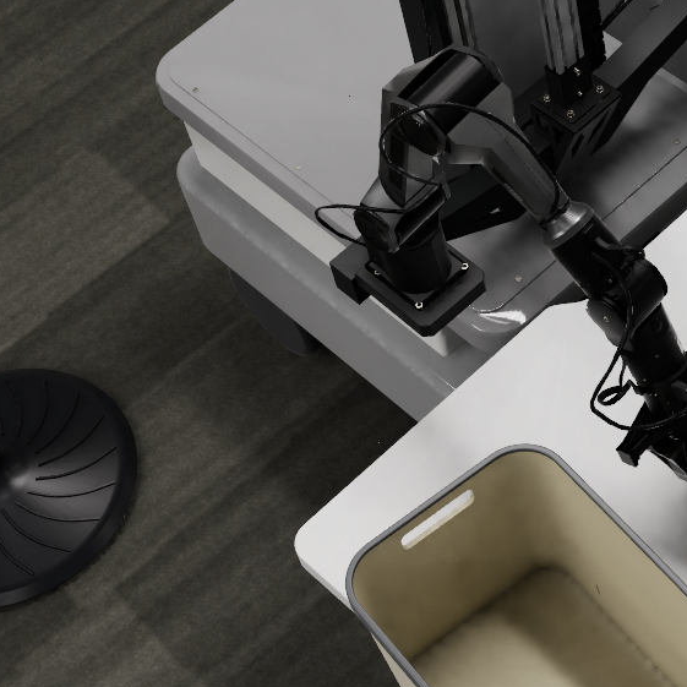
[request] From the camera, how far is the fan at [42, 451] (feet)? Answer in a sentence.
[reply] The camera is separated from the fan at [42, 451] by 10.7 feet.
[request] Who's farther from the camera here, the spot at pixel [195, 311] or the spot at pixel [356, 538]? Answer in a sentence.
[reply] Seen from the camera, of the spot at pixel [195, 311] and the spot at pixel [356, 538] the further one is the spot at pixel [195, 311].
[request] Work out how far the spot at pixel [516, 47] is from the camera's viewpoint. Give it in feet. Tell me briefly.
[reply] The depth of the spot at pixel [516, 47] is 8.2 feet.
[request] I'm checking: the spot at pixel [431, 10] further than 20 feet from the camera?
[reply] No
